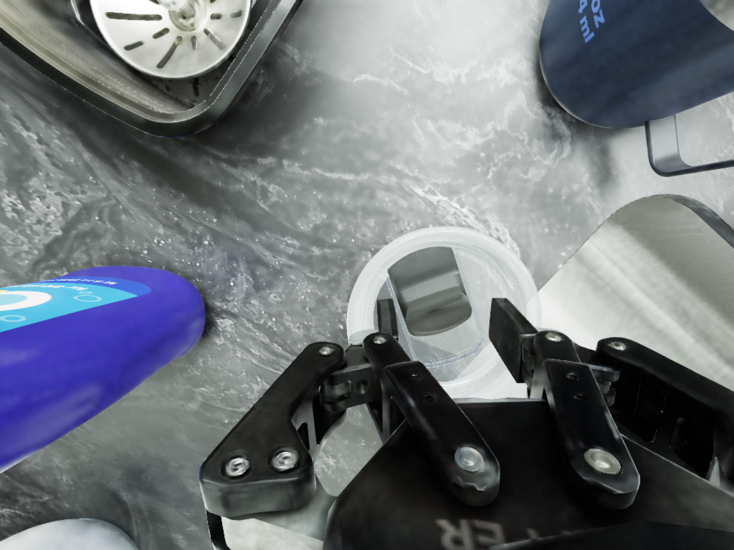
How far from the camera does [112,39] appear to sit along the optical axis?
0.181 metres

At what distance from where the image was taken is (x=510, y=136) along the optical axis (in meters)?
0.200

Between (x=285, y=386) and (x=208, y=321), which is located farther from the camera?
(x=208, y=321)

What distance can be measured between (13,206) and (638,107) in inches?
13.58

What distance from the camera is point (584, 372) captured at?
0.096 metres

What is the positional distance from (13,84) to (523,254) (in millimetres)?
316

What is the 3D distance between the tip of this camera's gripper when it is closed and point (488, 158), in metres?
0.098

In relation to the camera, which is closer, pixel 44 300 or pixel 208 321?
pixel 44 300

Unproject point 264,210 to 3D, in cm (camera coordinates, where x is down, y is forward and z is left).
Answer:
(-3.8, 21.1, 6.2)

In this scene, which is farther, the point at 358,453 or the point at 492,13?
the point at 358,453

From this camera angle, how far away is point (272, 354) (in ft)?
0.730

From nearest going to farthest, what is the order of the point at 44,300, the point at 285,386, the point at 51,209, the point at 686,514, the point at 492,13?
the point at 686,514, the point at 285,386, the point at 44,300, the point at 492,13, the point at 51,209

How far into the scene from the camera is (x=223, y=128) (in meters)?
0.206

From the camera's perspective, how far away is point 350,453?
0.752 ft

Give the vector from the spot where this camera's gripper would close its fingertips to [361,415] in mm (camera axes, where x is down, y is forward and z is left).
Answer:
(70, 54, 39)

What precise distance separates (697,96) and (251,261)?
225mm

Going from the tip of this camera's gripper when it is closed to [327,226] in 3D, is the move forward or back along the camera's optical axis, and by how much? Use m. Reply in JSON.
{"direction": "forward", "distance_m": 0.039}

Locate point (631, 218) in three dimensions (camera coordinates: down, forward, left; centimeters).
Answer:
(-4.6, 29.0, -21.7)

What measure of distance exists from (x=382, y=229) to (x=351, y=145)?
52 mm

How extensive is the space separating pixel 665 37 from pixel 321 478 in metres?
0.275

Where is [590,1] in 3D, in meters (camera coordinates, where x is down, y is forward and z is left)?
(-0.108, 0.139, -0.088)

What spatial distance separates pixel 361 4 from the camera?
0.194 meters

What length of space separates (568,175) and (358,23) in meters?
0.145

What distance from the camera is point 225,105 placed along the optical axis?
0.512ft

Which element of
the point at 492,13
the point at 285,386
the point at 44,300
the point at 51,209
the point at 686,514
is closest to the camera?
the point at 686,514

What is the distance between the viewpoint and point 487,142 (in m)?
0.201

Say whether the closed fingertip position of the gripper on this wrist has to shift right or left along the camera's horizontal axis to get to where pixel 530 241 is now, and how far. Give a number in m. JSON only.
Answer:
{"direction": "right", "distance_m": 0.061}
